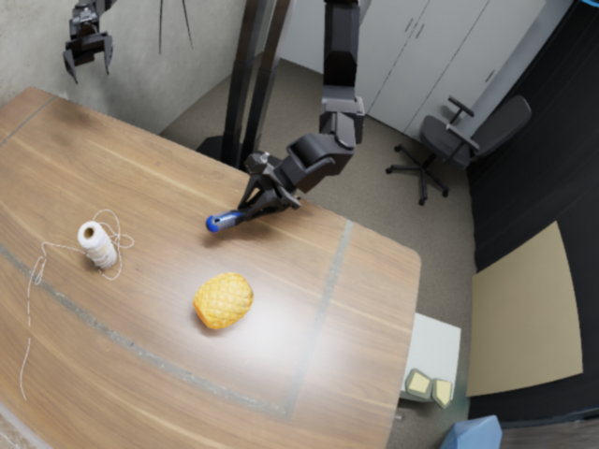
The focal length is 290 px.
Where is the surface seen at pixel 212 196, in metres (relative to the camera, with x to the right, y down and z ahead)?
(-0.195, -0.062, 0.621)

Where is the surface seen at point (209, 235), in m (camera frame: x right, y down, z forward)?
(-0.187, 0.022, 0.570)

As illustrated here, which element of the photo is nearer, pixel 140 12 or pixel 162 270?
pixel 162 270

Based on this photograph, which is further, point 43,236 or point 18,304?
point 43,236

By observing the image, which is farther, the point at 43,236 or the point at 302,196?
the point at 302,196

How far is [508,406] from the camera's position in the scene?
1.044 metres

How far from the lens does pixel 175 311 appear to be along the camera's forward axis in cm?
47.0

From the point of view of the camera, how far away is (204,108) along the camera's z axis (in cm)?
206.3

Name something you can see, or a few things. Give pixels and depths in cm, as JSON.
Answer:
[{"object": "white string spool", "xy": [96, 238], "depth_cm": 39.5}]

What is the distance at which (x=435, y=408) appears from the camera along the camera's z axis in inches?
51.10

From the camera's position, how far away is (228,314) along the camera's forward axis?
42.9cm

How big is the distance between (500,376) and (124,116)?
103.59 inches

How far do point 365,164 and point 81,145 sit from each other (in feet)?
6.488

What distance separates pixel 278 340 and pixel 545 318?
4.985 ft

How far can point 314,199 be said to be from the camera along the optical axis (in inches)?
73.06

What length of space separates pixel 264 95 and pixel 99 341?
0.886 m

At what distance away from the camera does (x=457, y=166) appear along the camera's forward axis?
181.9 cm

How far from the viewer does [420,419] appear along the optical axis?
4.087ft
